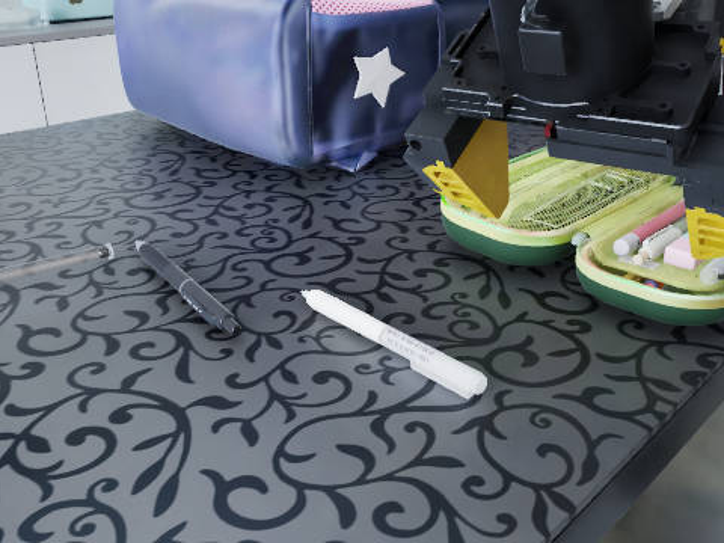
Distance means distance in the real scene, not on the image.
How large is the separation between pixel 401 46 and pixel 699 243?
16.25 inches

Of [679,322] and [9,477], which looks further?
[679,322]

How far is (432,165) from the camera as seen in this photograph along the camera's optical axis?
1.114 ft

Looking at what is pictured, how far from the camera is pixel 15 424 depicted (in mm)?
351

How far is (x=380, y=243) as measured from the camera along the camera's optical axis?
54.3 cm

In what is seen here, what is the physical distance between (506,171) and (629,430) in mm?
138

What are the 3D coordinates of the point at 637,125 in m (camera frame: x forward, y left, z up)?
(0.259, -0.095, 0.050)

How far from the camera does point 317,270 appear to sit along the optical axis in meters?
0.502

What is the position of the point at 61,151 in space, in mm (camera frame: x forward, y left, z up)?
(751, 298, 119)

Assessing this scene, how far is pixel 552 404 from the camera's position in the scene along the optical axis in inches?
14.33

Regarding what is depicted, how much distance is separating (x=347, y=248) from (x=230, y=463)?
237mm

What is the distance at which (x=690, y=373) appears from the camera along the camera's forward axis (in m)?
0.389

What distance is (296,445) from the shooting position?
1.104ft

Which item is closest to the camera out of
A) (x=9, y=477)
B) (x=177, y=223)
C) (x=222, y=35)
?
(x=9, y=477)

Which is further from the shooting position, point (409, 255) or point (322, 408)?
point (409, 255)

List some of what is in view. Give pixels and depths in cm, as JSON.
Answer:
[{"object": "slim white cylinder", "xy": [459, 380], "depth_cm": 37.0}, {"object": "clear pen", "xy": [41, 267], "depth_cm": 48.7}]

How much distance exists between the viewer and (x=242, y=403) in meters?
0.366

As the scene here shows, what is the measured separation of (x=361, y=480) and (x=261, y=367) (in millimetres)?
102
